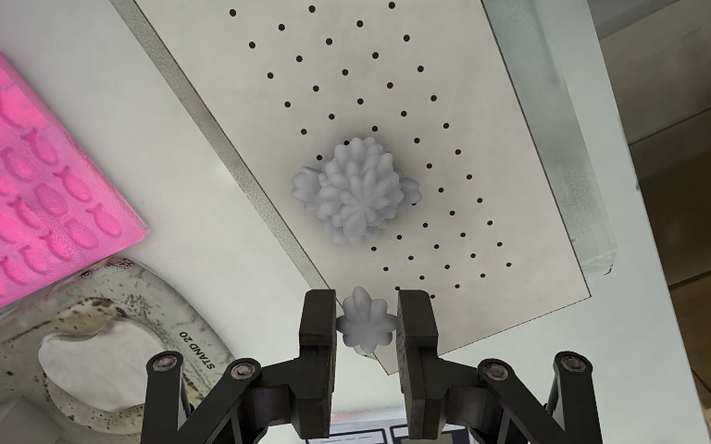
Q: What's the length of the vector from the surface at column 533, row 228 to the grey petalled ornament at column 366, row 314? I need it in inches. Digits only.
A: 3.2
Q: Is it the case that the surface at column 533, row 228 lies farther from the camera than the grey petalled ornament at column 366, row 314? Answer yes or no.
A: Yes
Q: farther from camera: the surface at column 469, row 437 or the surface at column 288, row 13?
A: surface at column 469, row 437
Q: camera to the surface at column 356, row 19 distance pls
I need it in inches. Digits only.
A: 5.3
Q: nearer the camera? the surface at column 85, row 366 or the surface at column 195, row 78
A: surface at column 195, row 78
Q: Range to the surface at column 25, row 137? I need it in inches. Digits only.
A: 11.6
